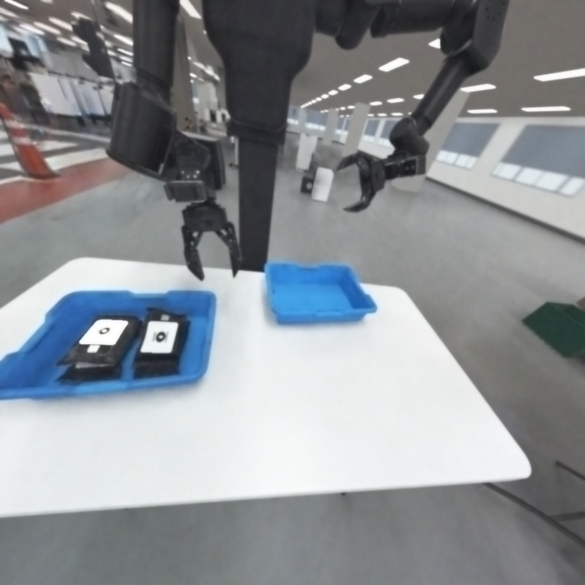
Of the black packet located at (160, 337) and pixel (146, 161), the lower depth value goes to pixel (146, 161).
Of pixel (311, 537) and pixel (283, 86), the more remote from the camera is pixel (311, 537).
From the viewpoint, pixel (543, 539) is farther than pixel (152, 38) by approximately 43 centimeters.
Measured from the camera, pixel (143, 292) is 59 centimeters away.
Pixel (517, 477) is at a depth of 39 centimeters.
